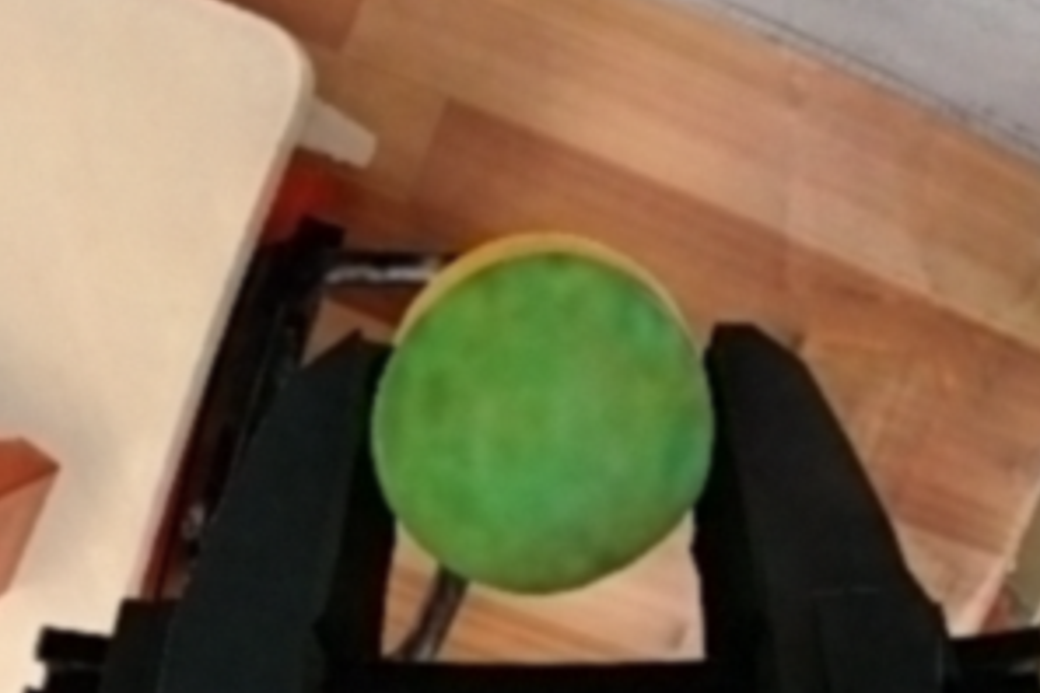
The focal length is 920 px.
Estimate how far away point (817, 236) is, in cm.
23.8
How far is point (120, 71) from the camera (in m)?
0.135
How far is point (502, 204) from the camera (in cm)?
23.7
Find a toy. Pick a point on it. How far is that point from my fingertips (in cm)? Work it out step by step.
Where the fingertips would meet: pixel (542, 383), depth ≈ 10.9 cm
Toy: pixel (527, 488), depth ≈ 7.7 cm
Forward = object depth - fingertip depth = 7.7 - 10.9 = -3.2 cm
Right of the fingertips ≈ -0.1 cm
Down from the fingertips ≈ 0.5 cm
Straight-line distance = √(forward² + right² + down²) = √((-3.2)² + (-0.1)² + 0.5²) = 3.2 cm
